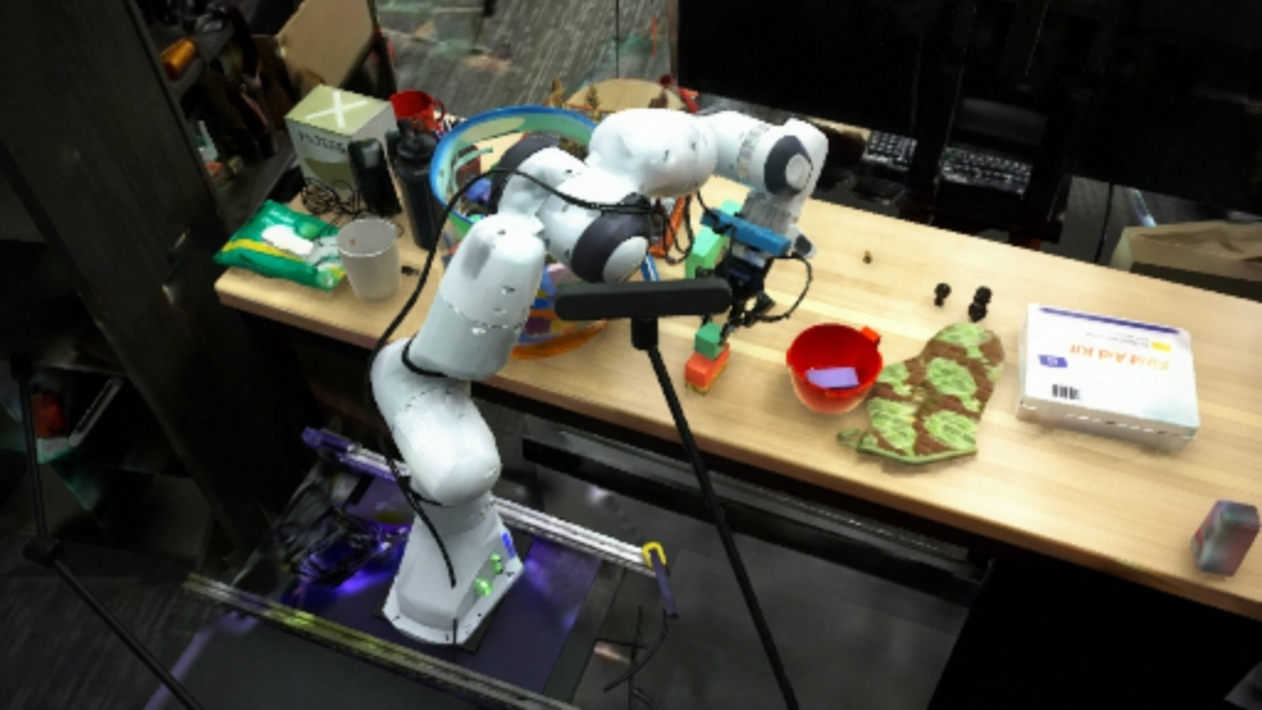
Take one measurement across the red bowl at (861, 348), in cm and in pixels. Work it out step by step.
True span: about 15.0 cm
Edge pixels: (788, 368), (881, 368)
Apparent span = 881 - 788 = 93 px
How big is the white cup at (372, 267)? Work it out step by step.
True span: about 14.8 cm
Edge pixels: (362, 217), (379, 303)
Apparent span = sqrt((379 - 362)^2 + (303 - 217)^2) = 88 px
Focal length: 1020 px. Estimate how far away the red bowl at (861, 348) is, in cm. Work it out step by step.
Distance from the camera = focal length * true span / apparent span = 1020 * 15.0 / 93 = 164.5 cm
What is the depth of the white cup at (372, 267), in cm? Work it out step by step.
Distance from the camera = focal length * true span / apparent span = 1020 * 14.8 / 88 = 171.5 cm
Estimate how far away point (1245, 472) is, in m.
1.490
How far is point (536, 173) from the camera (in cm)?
117.9
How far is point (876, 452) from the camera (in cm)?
149.3
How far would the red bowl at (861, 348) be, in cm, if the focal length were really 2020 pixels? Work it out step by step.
Distance from the camera = focal length * true span / apparent span = 2020 * 15.0 / 93 = 325.8 cm
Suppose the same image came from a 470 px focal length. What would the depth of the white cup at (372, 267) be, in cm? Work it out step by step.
Distance from the camera = focal length * true span / apparent span = 470 * 14.8 / 88 = 79.0 cm
